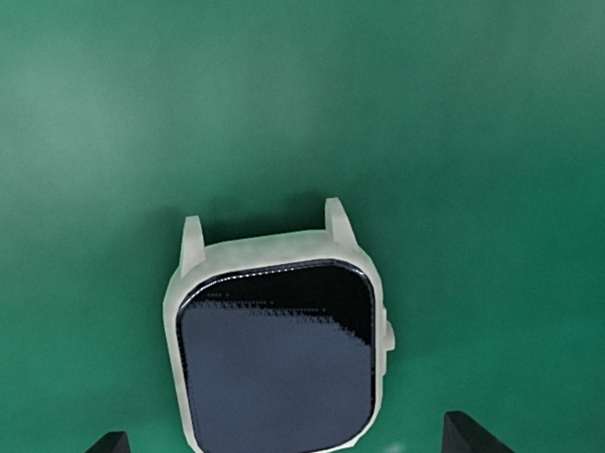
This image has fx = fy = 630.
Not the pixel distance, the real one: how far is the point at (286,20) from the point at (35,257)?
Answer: roughly 5.8 centimetres
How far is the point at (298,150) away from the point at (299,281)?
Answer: roughly 2.3 centimetres
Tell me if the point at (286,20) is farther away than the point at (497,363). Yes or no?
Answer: no
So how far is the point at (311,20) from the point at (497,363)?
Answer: roughly 8.7 centimetres
